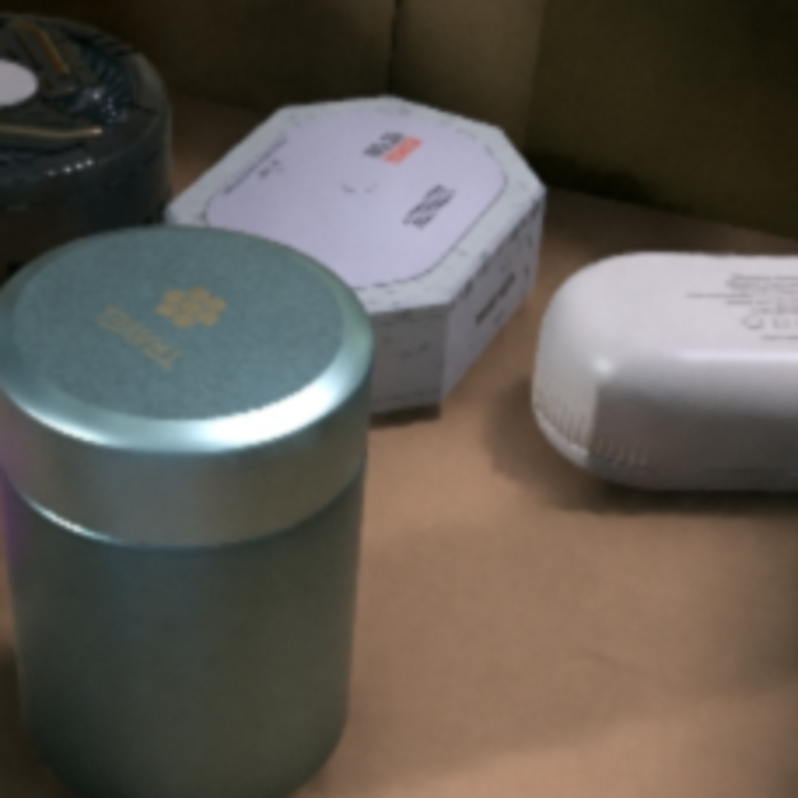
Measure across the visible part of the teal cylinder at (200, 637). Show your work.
Physical span ≈ 4.1 cm
Opposite edges: (14, 639), (353, 636)
Span in pixels = sqrt((353 - 14)^2 + (639 - 636)^2) = 339 px
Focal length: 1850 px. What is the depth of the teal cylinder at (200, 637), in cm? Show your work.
Depth = focal length * physical span / span in pixels = 1850 * 4.1 / 339 = 22.4 cm
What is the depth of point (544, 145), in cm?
34.8
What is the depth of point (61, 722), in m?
0.23
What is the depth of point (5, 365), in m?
0.20
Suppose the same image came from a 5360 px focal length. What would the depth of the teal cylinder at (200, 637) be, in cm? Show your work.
Depth = focal length * physical span / span in pixels = 5360 * 4.1 / 339 = 64.8 cm
